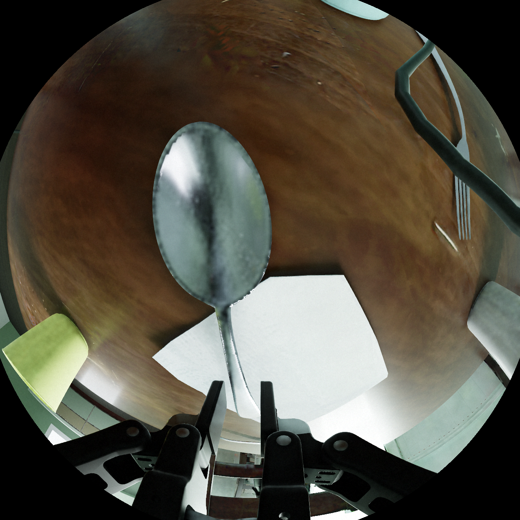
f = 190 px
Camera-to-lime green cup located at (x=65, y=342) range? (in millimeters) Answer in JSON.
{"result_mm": 98}
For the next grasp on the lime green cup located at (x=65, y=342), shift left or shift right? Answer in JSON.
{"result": "left"}
